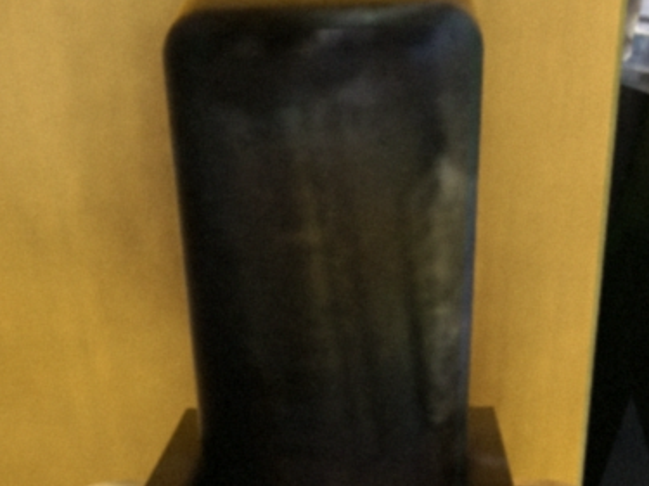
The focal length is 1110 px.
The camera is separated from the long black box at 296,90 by 0.147 m.
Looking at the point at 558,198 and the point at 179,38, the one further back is the point at 558,198.
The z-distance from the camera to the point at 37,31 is 0.186 m.
